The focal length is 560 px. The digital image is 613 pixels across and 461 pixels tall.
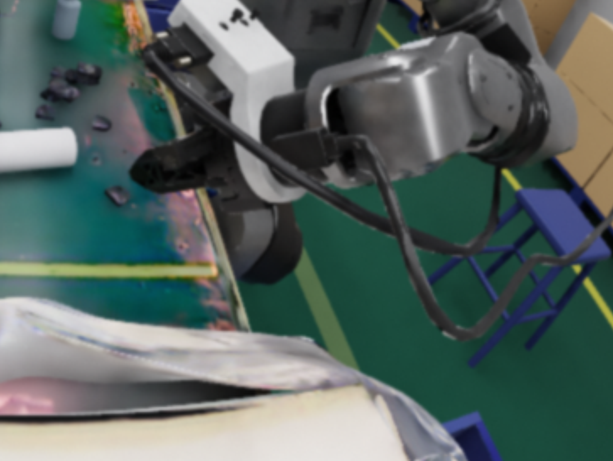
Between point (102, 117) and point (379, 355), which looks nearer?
point (102, 117)

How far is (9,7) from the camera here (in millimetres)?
554

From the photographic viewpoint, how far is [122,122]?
1.640ft

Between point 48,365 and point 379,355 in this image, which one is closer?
point 48,365

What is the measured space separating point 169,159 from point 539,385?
5.765 feet

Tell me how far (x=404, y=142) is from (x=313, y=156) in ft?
0.132

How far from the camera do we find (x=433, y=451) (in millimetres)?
350

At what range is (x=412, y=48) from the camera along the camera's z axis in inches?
10.88

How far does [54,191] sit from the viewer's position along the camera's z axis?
406 millimetres

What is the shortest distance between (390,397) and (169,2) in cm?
154.5

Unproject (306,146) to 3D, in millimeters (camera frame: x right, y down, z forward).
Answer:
(0, -37, 241)

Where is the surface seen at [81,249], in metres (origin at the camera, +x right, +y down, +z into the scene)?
(-0.163, 0.016, 0.383)

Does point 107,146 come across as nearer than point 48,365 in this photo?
No

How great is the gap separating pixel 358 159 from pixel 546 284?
136.6 centimetres

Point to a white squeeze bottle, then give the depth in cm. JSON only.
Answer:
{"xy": [53, 142], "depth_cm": 39.9}

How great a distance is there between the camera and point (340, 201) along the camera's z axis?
233 mm

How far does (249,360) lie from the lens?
0.345m

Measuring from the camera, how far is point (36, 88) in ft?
1.568
